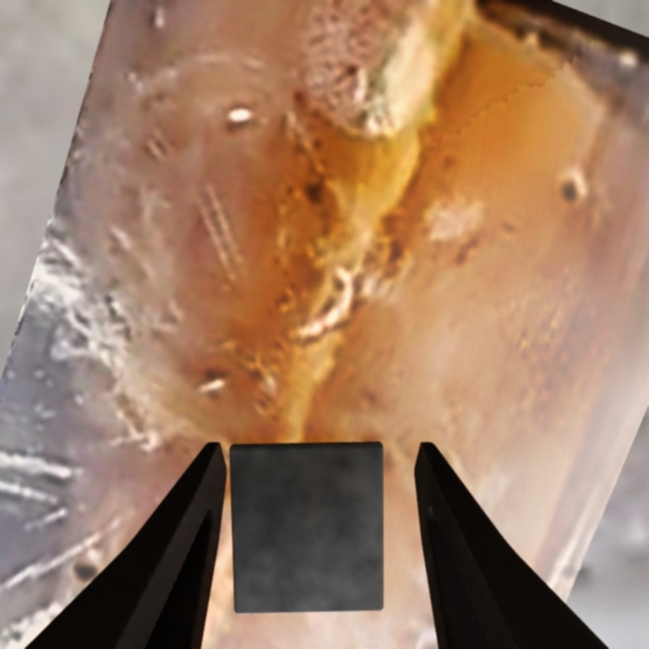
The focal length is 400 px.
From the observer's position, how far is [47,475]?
14.1 centimetres

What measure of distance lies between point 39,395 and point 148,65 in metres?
0.119

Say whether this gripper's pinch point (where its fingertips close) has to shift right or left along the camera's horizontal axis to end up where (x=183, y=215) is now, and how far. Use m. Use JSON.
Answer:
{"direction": "left", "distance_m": 0.047}

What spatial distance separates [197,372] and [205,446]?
0.045 metres

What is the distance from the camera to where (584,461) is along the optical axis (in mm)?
144

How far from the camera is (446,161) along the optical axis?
135mm

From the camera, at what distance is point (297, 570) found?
0.462 ft

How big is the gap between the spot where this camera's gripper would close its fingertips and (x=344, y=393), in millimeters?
37

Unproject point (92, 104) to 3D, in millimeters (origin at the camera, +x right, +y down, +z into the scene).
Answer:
(-77, -73, 133)

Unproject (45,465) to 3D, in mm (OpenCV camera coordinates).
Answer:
(-99, 50, 141)

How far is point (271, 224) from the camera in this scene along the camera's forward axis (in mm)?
136

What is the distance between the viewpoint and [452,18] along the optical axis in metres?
0.132

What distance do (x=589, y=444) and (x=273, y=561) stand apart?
0.120 meters

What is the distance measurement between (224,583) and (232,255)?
118 millimetres

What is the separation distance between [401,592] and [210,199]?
156mm

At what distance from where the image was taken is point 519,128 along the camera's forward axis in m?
0.135

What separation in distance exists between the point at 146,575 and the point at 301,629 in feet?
0.363

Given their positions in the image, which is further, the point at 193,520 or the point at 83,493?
the point at 83,493

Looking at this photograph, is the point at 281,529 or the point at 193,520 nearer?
the point at 193,520

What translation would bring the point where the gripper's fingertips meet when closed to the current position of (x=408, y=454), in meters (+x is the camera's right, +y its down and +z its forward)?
(0.031, 0.012, 0.036)

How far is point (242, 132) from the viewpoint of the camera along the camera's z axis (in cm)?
13.4

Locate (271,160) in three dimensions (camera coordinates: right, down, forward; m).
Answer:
(-0.018, -0.056, 0.135)

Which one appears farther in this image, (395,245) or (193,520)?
(395,245)

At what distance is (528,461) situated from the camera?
143 mm

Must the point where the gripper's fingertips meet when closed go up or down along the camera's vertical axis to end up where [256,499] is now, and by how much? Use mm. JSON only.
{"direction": "down", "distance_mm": 26}
